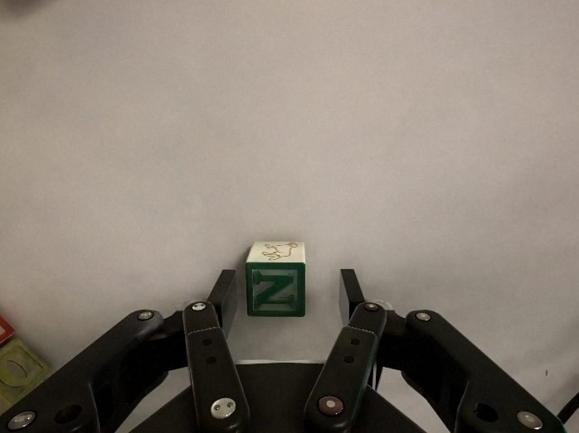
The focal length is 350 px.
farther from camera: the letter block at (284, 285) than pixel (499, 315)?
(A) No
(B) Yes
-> A
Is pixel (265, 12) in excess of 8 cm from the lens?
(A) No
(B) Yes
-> B
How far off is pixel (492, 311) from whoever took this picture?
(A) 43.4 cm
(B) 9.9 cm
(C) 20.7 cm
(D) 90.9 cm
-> C
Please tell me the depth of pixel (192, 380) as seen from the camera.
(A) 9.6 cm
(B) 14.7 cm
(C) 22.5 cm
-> A
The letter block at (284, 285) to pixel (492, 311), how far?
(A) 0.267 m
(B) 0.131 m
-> B
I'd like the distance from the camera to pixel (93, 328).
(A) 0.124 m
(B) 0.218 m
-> B
